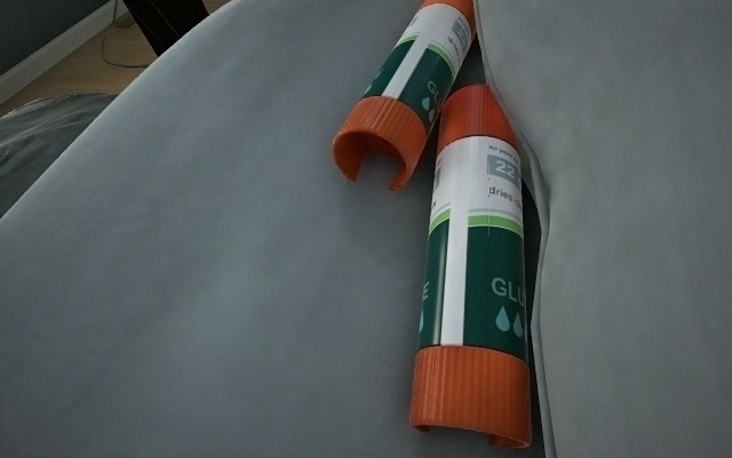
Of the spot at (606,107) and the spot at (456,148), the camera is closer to the spot at (606,107).
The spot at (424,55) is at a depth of 13.4 cm.
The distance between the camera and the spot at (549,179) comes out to 10.3 cm.
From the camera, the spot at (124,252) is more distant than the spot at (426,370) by 4.6 cm.
